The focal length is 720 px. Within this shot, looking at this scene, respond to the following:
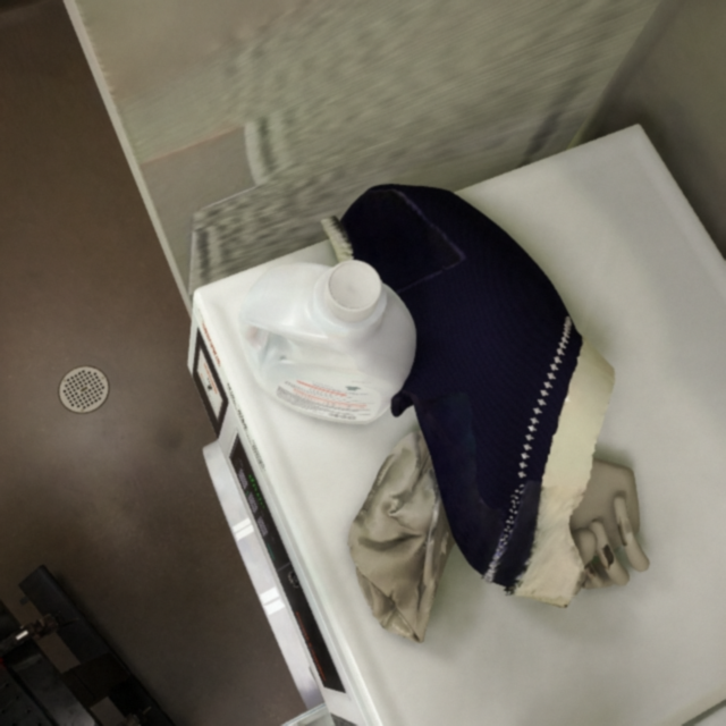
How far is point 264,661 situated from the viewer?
5.917 feet

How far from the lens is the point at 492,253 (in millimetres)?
758

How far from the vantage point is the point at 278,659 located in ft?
5.93

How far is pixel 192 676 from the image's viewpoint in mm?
1778

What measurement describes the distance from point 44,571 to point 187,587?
13.60 inches

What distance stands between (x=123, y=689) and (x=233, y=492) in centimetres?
84.5

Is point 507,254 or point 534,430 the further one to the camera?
point 507,254

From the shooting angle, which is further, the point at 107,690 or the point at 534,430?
the point at 107,690

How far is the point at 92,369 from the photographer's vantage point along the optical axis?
197.2 centimetres

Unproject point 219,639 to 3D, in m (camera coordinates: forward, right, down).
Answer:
(1.809, -0.363, 0.698)

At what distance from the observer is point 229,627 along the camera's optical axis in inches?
71.59

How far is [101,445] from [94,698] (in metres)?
0.71

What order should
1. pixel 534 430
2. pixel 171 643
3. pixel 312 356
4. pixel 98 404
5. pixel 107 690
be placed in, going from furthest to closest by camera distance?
pixel 98 404
pixel 171 643
pixel 107 690
pixel 534 430
pixel 312 356

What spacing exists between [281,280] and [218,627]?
1.42 meters

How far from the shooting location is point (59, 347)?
1.98 m

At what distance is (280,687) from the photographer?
1.79 meters

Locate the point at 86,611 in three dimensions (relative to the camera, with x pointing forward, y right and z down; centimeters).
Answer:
(179.8, -69.4, 62.6)

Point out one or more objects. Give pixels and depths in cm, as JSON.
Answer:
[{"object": "translucent white detergent jug", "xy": [298, 362], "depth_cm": 66.6}, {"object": "navy knit garment", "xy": [517, 432], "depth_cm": 71.5}, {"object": "beige cloth", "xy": [397, 594], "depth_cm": 76.5}]
